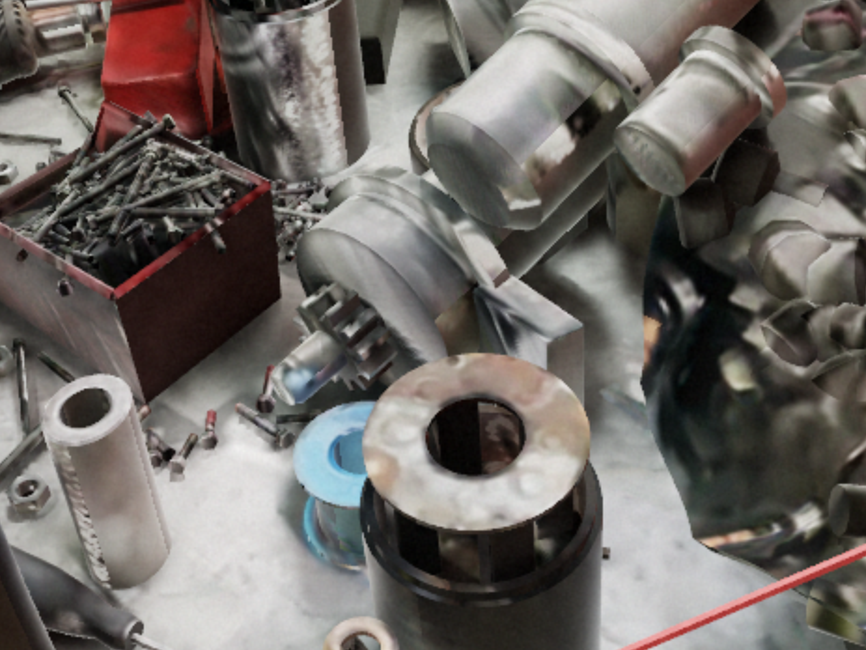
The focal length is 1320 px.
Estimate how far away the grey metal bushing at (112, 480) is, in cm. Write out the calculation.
Real size: about 3.4 cm
Endpoints: (64, 496), (152, 467)
Size in pixels = sqrt((152 - 64)^2 + (496 - 467)^2) = 93 px
Depth = focal length * real size / size in pixels = 1320 * 3.4 / 93 = 48.3 cm
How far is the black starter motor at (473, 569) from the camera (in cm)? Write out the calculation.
Real size: about 7.1 cm
Endpoints: (368, 569), (600, 569)
Size in pixels = 600 - 368 = 232 px
Depth = focal length * real size / size in pixels = 1320 * 7.1 / 232 = 40.4 cm
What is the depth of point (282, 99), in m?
0.692
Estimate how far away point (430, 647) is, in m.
0.404
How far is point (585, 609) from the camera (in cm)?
40.9
